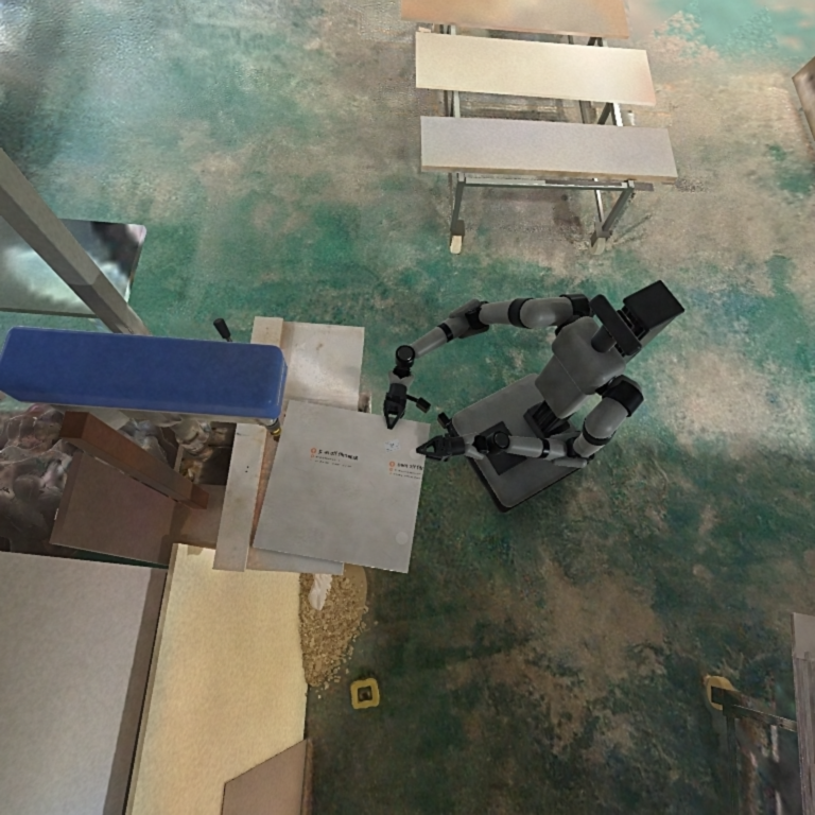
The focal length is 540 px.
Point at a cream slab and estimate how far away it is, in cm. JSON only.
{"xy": [435, 79], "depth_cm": 263.1}
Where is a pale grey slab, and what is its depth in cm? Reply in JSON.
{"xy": [506, 144], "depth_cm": 249.4}
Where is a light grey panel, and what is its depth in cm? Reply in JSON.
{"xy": [346, 486], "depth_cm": 158.6}
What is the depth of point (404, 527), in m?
1.56
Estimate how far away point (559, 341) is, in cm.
156.0
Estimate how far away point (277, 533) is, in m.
1.53
